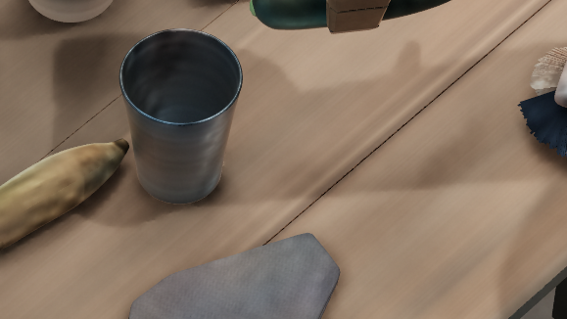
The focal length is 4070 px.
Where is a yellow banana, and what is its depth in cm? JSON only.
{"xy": [26, 198], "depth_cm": 252.1}
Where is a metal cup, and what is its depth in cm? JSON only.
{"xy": [163, 97], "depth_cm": 256.3}
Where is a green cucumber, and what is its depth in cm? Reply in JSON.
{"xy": [295, 8], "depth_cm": 250.2}
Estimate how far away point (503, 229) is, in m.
2.570
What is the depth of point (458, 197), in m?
2.584
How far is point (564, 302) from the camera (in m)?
2.904
